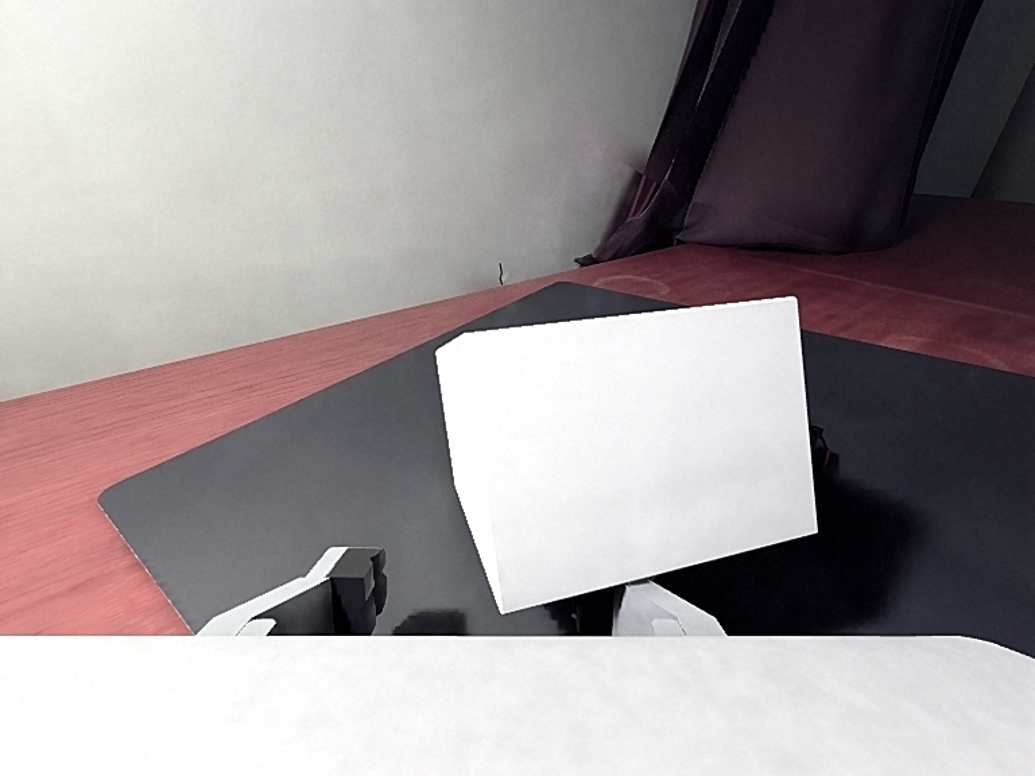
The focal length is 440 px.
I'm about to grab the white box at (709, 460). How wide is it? Just about 6.2 cm.
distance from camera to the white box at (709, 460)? Roughly 10.7 cm from the viewpoint.
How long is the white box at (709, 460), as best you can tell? It measures roughly 9.8 cm.
